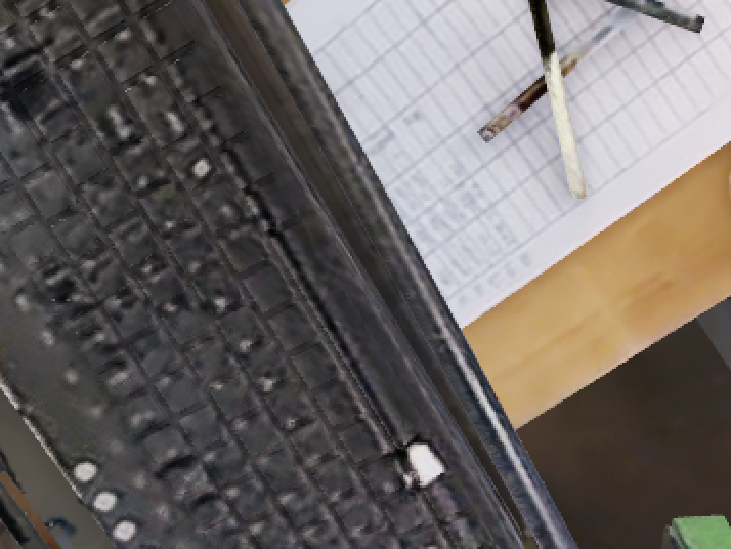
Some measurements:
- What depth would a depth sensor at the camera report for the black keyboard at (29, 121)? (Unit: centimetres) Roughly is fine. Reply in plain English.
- Estimated at 40 cm.
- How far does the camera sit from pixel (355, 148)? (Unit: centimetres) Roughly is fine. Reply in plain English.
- It's about 39 cm away.
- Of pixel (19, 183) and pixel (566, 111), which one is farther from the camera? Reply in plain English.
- Pixel (566, 111) is further.
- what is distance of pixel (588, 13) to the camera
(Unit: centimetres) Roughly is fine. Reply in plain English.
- Depth: 56 cm.
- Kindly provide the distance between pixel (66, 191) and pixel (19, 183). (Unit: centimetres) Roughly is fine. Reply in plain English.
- Around 2 cm.
